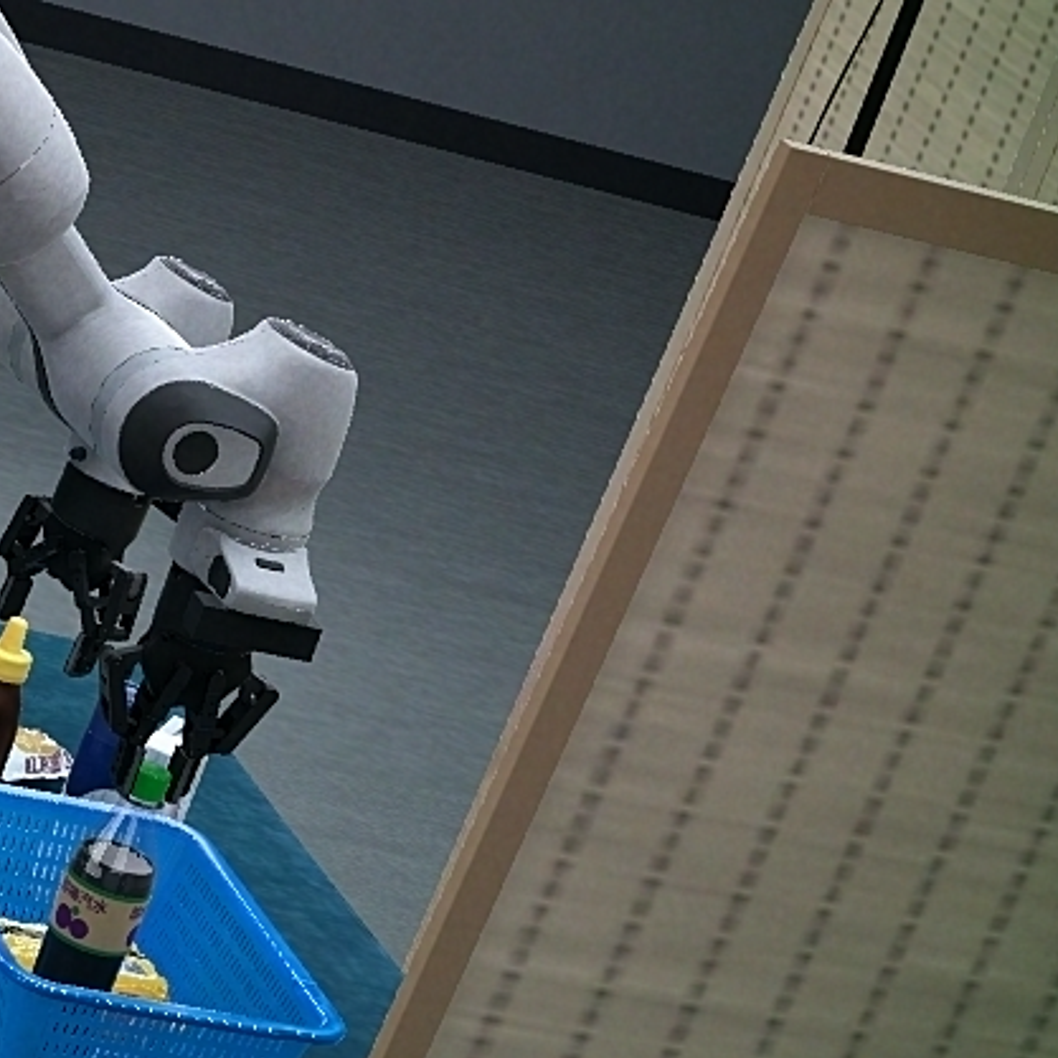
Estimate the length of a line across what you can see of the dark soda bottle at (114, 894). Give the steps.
Physical span ≈ 6.1 cm
Opposite edges: (63, 877), (147, 905)
Apparent span = √((147 - 63)² + (905 - 877)²) = 89 px
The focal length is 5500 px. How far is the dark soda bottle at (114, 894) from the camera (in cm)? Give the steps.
Distance = focal length × physical span / apparent span = 5500 × 6.1 / 89 = 377.0 cm
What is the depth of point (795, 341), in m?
2.91
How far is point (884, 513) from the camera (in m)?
2.97
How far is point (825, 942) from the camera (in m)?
3.08
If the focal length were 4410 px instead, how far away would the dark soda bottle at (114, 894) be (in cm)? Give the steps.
Distance = focal length × physical span / apparent span = 4410 × 6.1 / 89 = 302.3 cm
